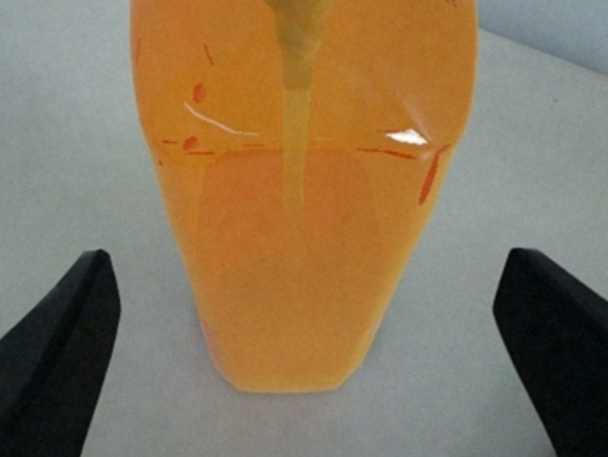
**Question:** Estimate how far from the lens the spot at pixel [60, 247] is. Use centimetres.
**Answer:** 30.9 centimetres

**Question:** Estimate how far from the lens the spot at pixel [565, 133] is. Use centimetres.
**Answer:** 37.3 centimetres

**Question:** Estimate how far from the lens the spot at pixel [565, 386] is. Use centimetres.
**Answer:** 11.7 centimetres

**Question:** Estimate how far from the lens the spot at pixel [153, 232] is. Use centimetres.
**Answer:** 31.7 centimetres

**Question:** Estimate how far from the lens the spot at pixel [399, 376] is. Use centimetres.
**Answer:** 28.0 centimetres

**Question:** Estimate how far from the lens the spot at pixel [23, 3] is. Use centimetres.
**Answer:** 42.6 centimetres

